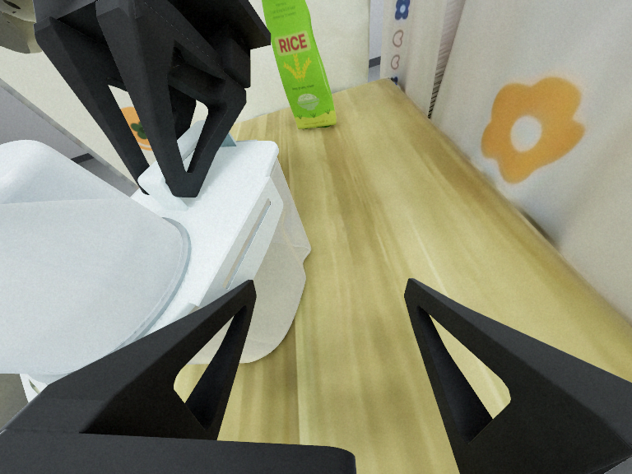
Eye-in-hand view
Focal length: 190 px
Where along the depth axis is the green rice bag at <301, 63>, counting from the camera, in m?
Depth: 0.344 meters.
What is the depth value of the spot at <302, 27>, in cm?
30.6 centimeters, roughly.
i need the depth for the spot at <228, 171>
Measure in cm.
That's 14.0 centimeters.
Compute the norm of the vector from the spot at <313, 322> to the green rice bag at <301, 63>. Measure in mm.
Close to 426 millimeters.
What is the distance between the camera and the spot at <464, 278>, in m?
0.212 meters or so.
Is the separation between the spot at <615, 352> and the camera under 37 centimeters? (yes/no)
yes
